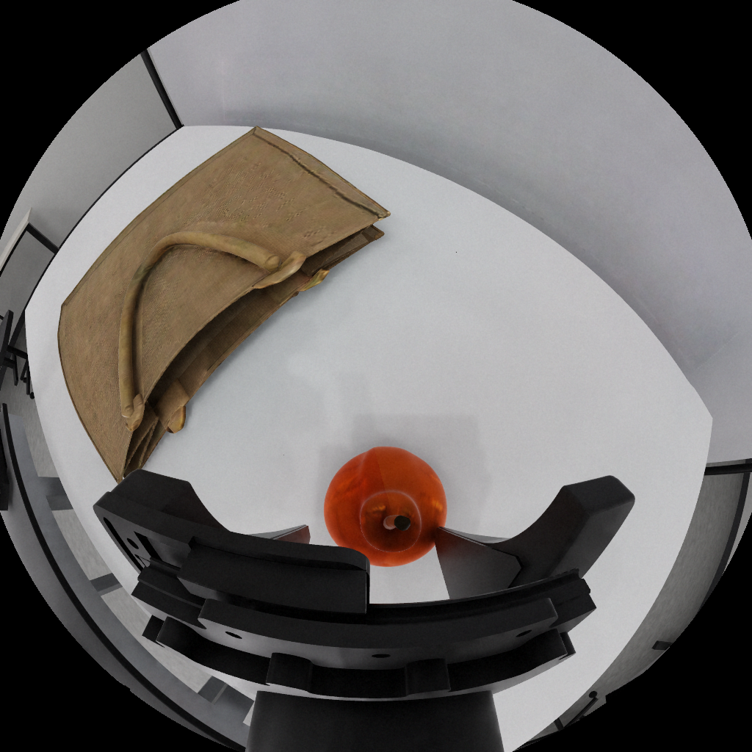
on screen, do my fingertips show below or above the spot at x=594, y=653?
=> above
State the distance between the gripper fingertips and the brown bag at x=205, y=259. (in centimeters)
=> 25.4cm
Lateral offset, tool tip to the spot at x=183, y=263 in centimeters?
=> left by 18.1cm
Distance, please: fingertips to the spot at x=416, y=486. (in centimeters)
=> 3.9cm
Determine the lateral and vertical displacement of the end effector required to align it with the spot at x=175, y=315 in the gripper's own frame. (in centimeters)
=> left by 16.2cm / up by 12.2cm
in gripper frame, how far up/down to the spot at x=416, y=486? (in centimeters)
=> up by 2.7cm
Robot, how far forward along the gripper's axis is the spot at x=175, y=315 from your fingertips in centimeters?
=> 8.3cm
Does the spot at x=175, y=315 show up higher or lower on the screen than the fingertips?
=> higher
